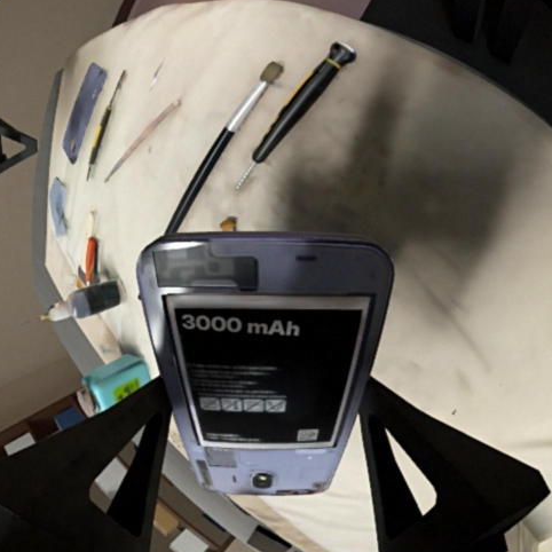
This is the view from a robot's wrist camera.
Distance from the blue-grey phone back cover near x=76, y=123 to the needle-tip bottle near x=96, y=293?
approx. 278 mm

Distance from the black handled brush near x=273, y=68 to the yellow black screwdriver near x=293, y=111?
approx. 43 mm

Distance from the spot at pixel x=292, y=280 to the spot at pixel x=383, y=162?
approx. 119 mm

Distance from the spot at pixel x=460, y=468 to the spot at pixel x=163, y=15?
approx. 401 mm

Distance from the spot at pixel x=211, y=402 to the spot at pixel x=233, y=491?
approx. 86 mm

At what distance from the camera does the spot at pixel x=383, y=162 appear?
approx. 154 mm

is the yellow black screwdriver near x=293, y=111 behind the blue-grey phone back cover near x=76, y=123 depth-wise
no

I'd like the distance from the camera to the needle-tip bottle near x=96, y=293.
approx. 281 mm

